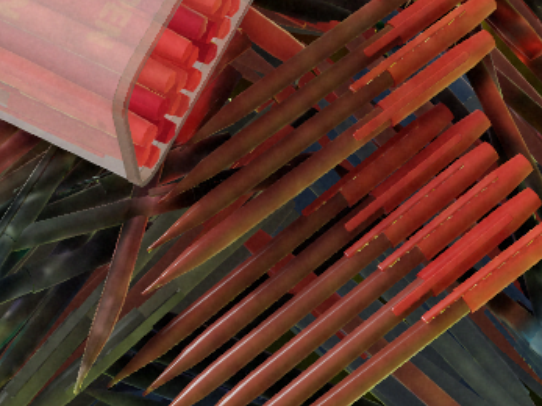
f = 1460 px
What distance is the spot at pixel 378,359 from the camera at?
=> 44.9 centimeters
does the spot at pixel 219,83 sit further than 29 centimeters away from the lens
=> Yes
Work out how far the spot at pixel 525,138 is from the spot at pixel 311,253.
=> 9.6 centimeters
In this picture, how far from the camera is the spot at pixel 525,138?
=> 51.0 centimeters
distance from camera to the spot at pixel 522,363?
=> 49.0 centimeters
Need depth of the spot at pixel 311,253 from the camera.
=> 46.5 centimeters
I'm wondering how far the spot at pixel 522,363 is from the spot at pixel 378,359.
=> 6.5 centimeters
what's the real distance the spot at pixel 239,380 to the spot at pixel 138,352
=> 3.5 centimeters
